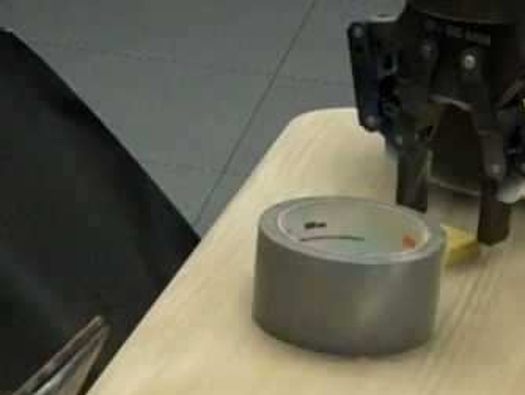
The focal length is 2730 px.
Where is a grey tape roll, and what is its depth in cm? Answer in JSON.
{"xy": [304, 263], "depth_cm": 129.5}
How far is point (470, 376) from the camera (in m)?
1.302
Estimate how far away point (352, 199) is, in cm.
137.5
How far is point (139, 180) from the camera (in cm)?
191.4
